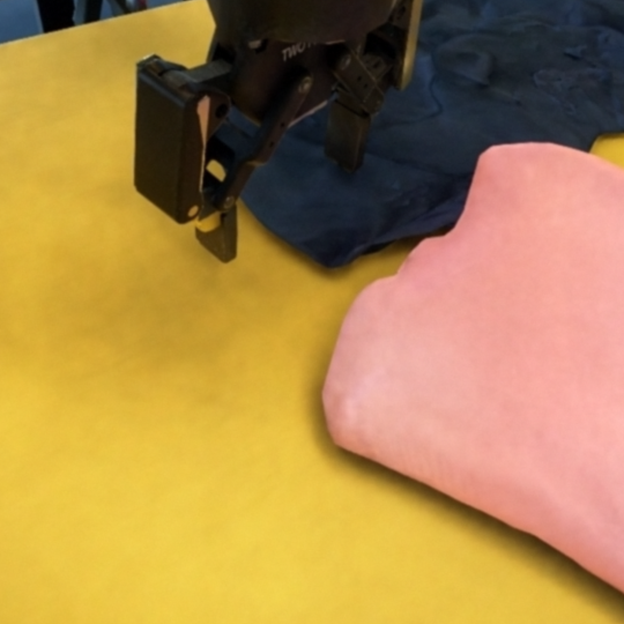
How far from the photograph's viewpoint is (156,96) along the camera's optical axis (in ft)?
0.824

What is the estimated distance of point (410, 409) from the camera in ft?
0.889

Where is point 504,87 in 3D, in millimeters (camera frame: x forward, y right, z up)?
(470, 128, 149)

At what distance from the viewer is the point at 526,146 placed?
255 millimetres

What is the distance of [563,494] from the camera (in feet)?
0.845

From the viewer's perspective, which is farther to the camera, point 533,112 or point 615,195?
point 533,112

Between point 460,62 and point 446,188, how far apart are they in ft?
0.432

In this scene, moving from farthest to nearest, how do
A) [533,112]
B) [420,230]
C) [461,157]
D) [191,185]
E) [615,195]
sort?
[533,112] > [461,157] > [420,230] > [191,185] > [615,195]

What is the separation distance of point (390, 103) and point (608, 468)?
28.3 centimetres

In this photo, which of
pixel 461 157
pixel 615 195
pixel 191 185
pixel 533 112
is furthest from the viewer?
pixel 533 112

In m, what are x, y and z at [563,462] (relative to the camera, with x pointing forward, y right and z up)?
(0.255, 0.088, -0.053)

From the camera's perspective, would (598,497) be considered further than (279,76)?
No

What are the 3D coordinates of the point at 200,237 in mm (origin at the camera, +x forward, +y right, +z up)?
(337, -52, 35)

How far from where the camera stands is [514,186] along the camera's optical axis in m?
0.259

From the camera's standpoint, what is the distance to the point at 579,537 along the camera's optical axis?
0.855 ft

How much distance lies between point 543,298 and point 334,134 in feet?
0.527

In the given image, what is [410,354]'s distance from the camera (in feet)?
0.878

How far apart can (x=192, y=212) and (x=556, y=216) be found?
5.45 inches

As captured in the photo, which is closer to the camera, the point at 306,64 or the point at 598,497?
the point at 598,497

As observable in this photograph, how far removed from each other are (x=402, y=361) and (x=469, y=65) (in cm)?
28.6

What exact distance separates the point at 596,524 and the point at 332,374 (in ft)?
0.359

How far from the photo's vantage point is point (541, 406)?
0.841 feet

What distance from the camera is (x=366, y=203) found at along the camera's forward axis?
1.238 feet
